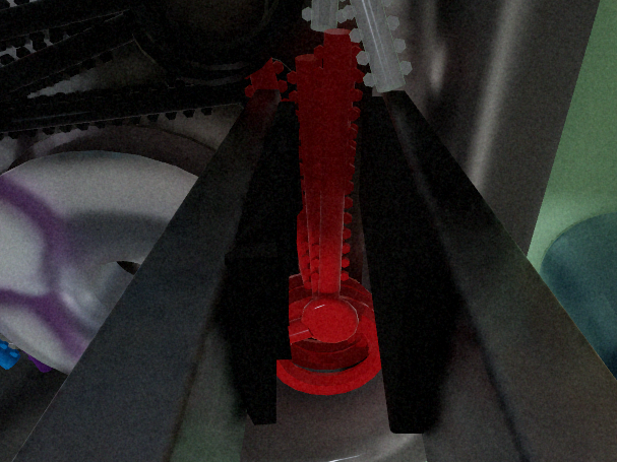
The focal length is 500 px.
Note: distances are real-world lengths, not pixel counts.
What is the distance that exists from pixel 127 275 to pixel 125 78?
0.151 ft

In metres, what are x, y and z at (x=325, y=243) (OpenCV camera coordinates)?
(0.003, 0.002, 0.090)

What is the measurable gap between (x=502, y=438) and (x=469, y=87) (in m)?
0.050

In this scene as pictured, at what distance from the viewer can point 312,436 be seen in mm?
120

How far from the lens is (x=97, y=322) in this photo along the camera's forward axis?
105mm

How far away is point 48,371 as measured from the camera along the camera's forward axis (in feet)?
0.424

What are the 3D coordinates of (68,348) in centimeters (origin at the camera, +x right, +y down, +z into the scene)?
(-5.1, 2.5, 11.0)

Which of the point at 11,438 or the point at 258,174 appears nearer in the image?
the point at 258,174

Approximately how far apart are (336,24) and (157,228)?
4.7 cm

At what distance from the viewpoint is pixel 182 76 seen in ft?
0.248

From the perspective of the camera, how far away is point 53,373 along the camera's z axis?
0.130 m

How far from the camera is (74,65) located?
0.079 meters

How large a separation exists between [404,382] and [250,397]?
0.53 inches

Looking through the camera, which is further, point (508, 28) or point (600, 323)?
point (600, 323)

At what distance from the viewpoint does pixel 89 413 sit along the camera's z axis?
2.6 cm

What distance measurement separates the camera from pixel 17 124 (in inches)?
3.44

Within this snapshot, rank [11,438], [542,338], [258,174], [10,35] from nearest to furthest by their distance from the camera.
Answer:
[542,338]
[258,174]
[10,35]
[11,438]
